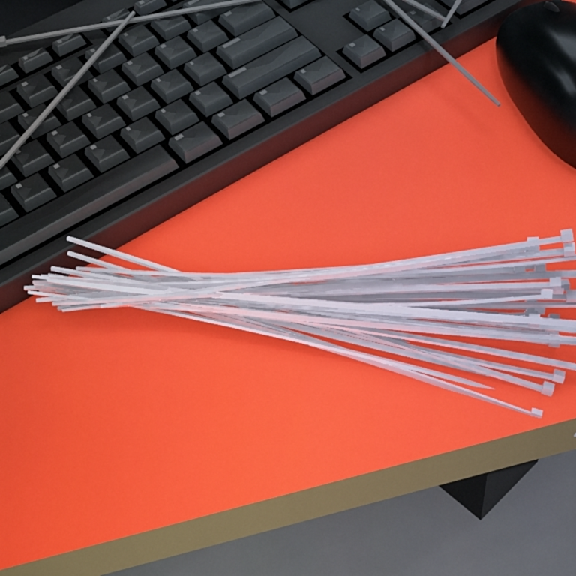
### Tell me the distance from the camera to the cable tie at column 50, row 34.
Seen from the camera, the cable tie at column 50, row 34 lies at a depth of 50.2 centimetres.

### Tell me the distance from the camera to the spot at pixel column 316, row 325.
Seen from the camera, the spot at pixel column 316, row 325 lies at a depth of 40.7 centimetres.

### Tell me the distance from the camera to the spot at pixel column 73, row 84.
Seen from the camera, the spot at pixel column 73, row 84 lies at a depth of 47.9 centimetres.

### Tell me the distance from the camera to the spot at pixel column 436, row 44.
Seen from the camera, the spot at pixel column 436, row 44 lies at a depth of 48.7 centimetres.

### Tell me the distance from the camera to the spot at pixel column 181, row 304.
Seen from the camera, the spot at pixel column 181, row 304 lies at a depth of 41.2 centimetres.

### Tell me the distance from the camera to the spot at pixel column 16, row 293.
Seen from the camera, the spot at pixel column 16, row 293 lies at a depth of 43.3 centimetres.

